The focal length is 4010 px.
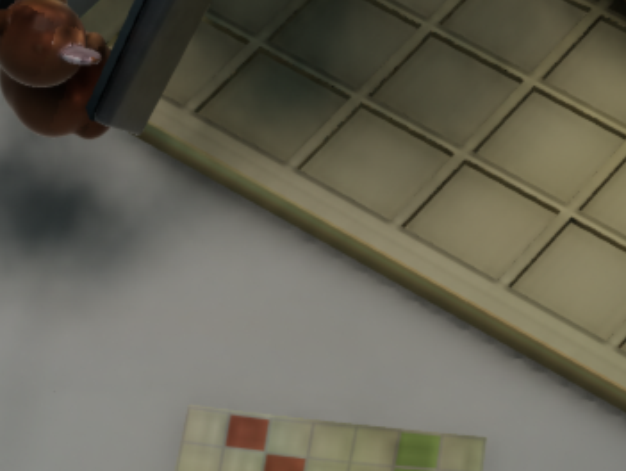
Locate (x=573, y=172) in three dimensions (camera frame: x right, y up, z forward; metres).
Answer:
(0.060, 0.015, 0.926)

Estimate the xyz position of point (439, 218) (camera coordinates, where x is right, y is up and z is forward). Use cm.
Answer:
(2.9, 0.4, 91.5)

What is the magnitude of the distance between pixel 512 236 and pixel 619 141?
0.129 ft

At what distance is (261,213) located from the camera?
922 mm

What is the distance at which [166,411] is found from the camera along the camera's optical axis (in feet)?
2.898

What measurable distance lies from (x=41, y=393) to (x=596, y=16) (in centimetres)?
17.0

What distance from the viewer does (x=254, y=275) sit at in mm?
910

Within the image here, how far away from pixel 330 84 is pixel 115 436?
0.361 ft

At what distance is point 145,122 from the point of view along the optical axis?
888 millimetres

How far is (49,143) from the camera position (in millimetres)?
933

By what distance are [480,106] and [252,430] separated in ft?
0.353

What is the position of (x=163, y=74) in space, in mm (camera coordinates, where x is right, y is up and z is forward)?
(-33, 36, 883)

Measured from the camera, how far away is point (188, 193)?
92.5 centimetres

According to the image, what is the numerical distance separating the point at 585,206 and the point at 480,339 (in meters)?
0.043

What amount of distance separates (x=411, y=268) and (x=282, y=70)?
0.222 feet

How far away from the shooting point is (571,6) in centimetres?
96.1

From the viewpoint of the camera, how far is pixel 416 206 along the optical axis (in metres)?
0.915

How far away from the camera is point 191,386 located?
888 millimetres
